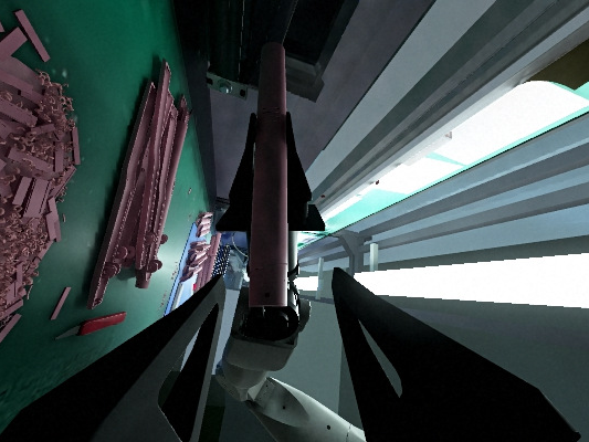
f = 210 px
Input: Quick check: how far is pixel (38,183) from pixel (111,261) (inches)? A rough figure will do. Answer in a sentence.
Output: Pixel (111,261) lies at a distance from pixel (38,183) of about 6in.
Input: How far off is pixel (111,261) from whoever took this picture (inches)? A rough figure will do. Answer in a sentence.
Output: The distance between the lens and pixel (111,261) is 10in.
Input: Would you say pixel (80,87) sits under 2.8in away from the camera? (Y/N)
Output: N
Input: Please compute the straight-line distance between pixel (267,358) and pixel (87,87). In inches, please. A rough figure will do. Answer in a sentence.
Output: Measured point to point, pixel (267,358) and pixel (87,87) are 14in apart.
Input: depth of pixel (38,183)
In inches, please. A rough figure will do. Answer in a sentence.
Output: The depth of pixel (38,183) is 5in.
Input: Checking: how far is pixel (267,358) from my camera right now (inches)? A rough figure will do. Answer in a sentence.
Output: Seen from the camera, pixel (267,358) lies at a depth of 11in.
Input: Pixel (87,87) — depth (inches)? A rough figure will do. Answer in a sentence.
Output: In this image, the depth of pixel (87,87) is roughly 7in.
